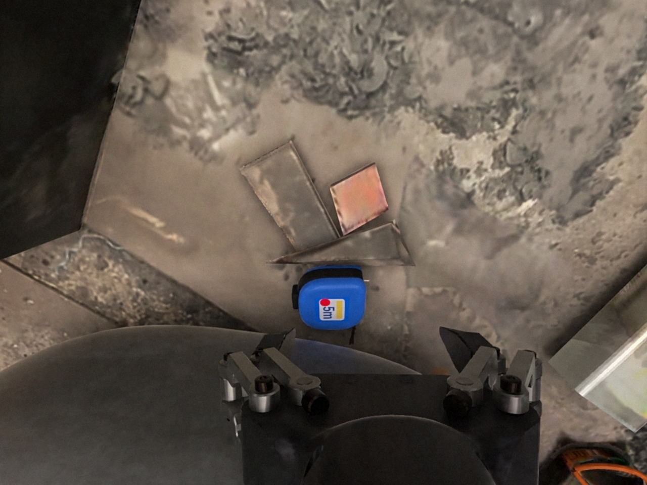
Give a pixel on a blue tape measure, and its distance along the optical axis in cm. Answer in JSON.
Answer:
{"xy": [334, 303], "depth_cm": 32.3}

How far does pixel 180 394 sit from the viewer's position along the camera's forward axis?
8.89 inches

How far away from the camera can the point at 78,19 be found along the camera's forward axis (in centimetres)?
24.0

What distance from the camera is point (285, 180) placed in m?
0.317

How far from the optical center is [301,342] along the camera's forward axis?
0.309 metres

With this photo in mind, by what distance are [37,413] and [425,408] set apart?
22.0 cm

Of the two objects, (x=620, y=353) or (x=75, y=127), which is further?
(x=620, y=353)

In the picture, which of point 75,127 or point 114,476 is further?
point 75,127

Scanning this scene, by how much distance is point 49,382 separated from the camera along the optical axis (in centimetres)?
23.5

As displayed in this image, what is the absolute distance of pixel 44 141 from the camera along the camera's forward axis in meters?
0.257

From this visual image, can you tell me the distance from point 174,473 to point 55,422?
3.06 inches

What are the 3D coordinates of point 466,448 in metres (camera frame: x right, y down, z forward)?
(0.033, 0.048, 0.085)

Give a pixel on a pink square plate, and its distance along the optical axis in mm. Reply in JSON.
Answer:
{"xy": [365, 195], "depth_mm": 320}

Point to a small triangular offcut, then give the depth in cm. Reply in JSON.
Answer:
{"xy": [391, 249], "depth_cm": 32.6}

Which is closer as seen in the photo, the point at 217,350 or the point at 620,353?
the point at 217,350

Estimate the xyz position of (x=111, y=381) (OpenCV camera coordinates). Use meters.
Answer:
(-0.134, 0.088, 0.233)

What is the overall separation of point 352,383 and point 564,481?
403 millimetres

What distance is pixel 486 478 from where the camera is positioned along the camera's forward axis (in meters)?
0.078

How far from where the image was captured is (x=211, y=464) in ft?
0.615

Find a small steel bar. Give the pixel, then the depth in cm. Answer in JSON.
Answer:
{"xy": [296, 205], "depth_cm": 32.3}
